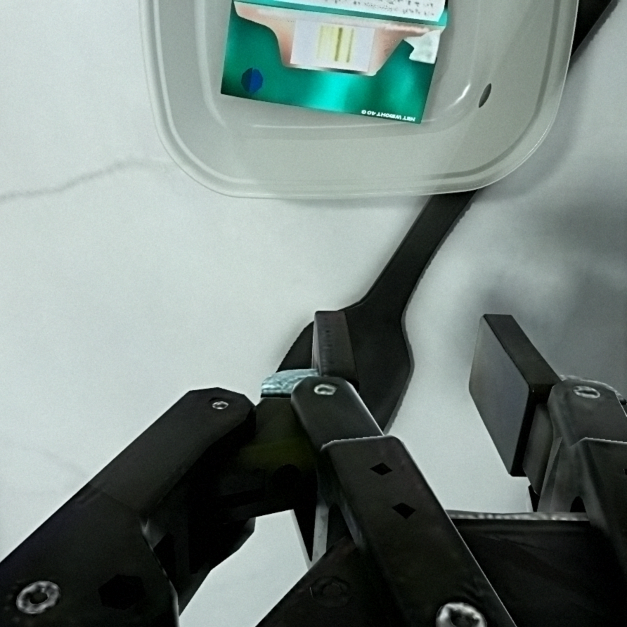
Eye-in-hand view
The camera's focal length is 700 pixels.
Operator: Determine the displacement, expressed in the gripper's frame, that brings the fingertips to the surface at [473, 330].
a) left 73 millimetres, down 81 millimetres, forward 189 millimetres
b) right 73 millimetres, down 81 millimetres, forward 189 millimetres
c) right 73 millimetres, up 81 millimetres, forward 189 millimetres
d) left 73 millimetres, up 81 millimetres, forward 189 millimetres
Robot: b)
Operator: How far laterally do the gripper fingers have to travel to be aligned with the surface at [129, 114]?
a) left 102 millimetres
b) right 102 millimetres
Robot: a)
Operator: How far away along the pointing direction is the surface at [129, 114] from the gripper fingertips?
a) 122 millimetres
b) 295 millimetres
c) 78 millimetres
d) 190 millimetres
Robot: d)
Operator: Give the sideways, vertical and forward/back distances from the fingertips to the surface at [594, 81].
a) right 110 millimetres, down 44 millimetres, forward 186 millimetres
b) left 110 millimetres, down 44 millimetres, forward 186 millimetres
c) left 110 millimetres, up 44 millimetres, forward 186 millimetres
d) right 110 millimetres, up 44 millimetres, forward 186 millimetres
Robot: d)
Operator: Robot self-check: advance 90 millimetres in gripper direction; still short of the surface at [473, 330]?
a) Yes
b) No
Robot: a)
